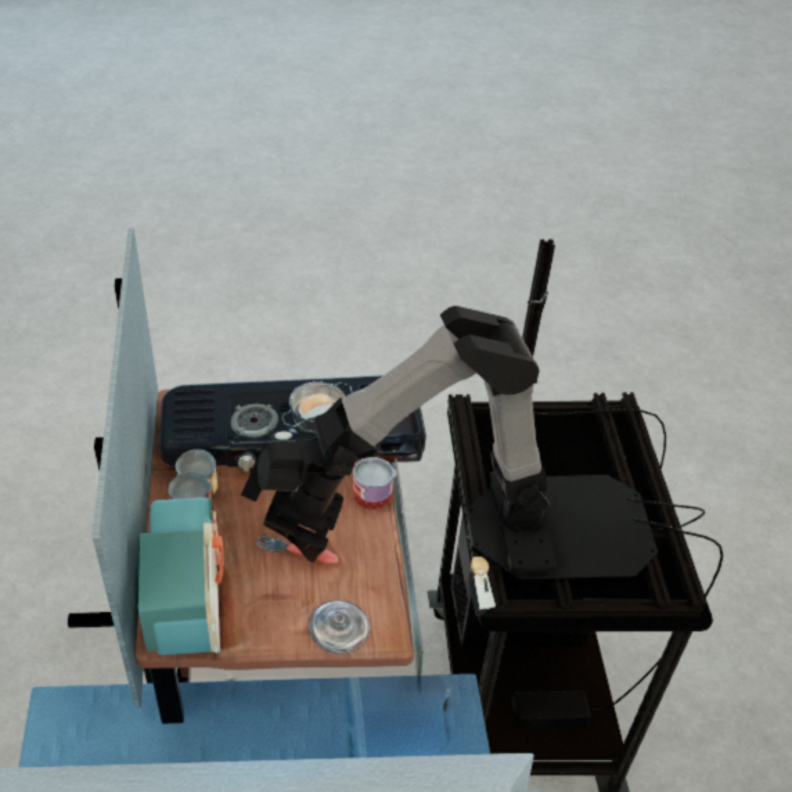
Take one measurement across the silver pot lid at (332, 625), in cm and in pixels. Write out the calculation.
Real size: about 9.2 cm
Edge pixels: (307, 628), (369, 623)
Size in the image = sqrt((369 - 307)^2 + (628 - 623)^2) = 62 px
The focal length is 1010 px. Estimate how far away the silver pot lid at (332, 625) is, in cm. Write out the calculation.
Depth = focal length * real size / size in the image = 1010 * 9.2 / 62 = 149.9 cm
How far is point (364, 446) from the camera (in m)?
1.39
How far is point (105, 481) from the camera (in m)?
1.33
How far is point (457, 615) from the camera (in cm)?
215.2
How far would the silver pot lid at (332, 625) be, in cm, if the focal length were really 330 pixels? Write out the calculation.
Depth = focal length * real size / size in the image = 330 * 9.2 / 62 = 49.0 cm
